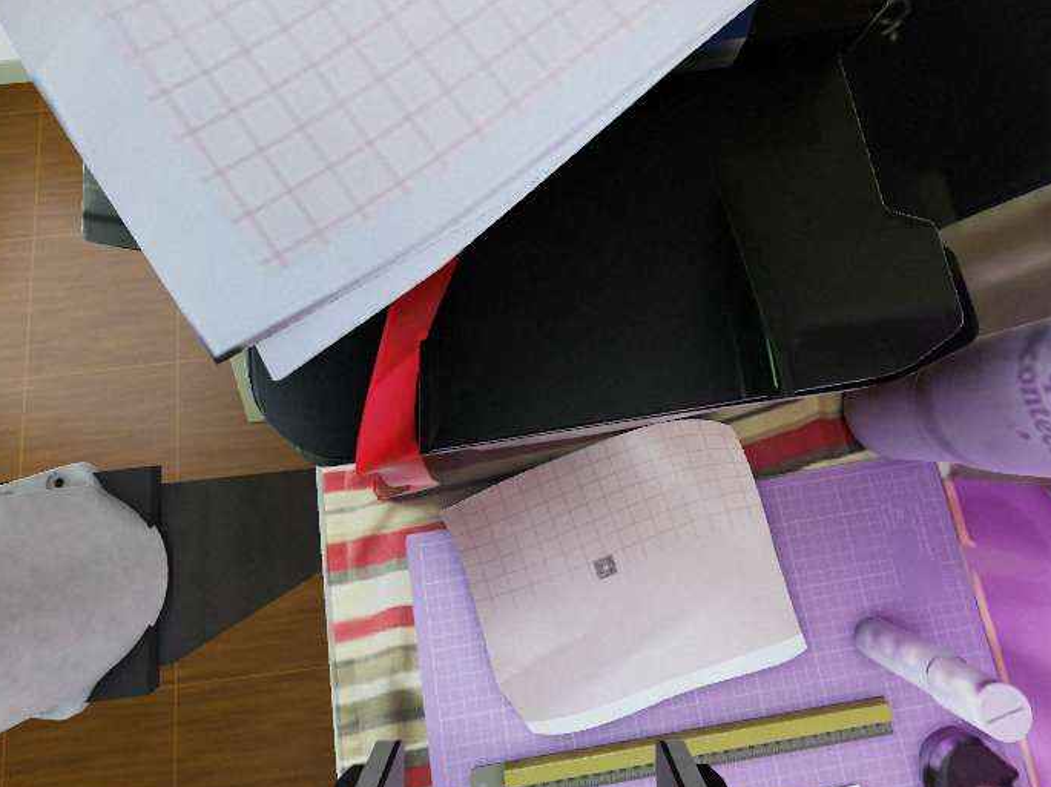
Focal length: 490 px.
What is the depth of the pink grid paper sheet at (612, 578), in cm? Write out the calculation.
Actual span ~ 24.2 cm
Edge pixels: (480, 623), (768, 526)
Span in the image = sqrt((768 - 480)**2 + (623 - 526)**2) = 304 px
Depth = focal length * actual span / span in the image = 490 * 24.2 / 304 = 39.0 cm
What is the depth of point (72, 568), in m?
0.326
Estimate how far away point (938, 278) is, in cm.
22.2
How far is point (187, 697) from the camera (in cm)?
132.6
